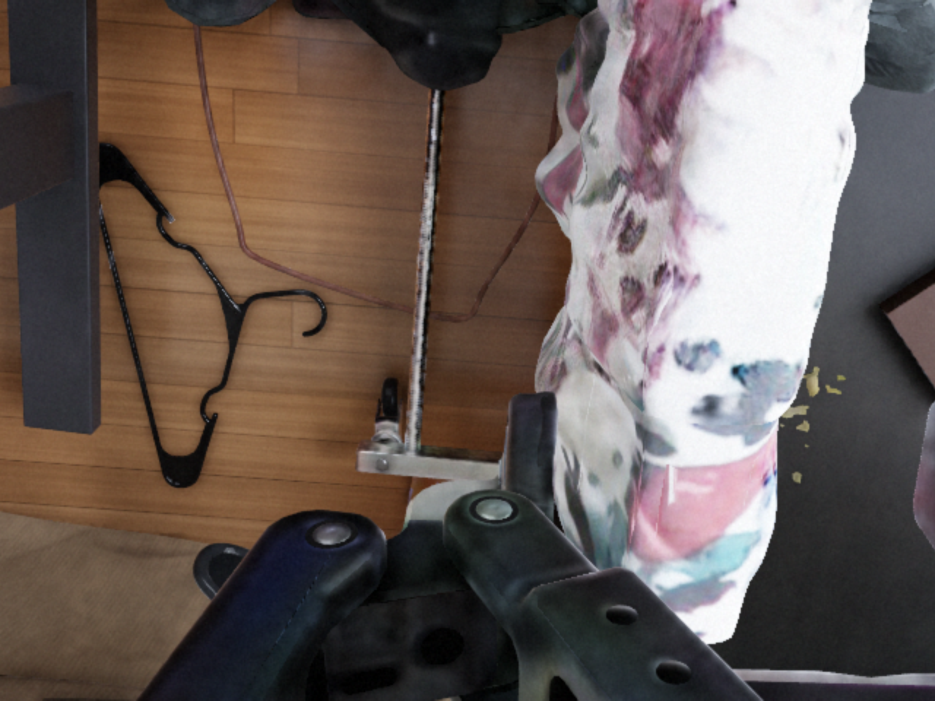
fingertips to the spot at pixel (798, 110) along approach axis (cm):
6.9
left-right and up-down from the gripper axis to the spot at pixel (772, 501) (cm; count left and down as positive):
[-2.7, +5.3]
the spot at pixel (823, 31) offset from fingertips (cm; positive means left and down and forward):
[-2.7, -6.2, +6.9]
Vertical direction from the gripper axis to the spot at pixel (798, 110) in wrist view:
up
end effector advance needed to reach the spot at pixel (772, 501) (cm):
7.4
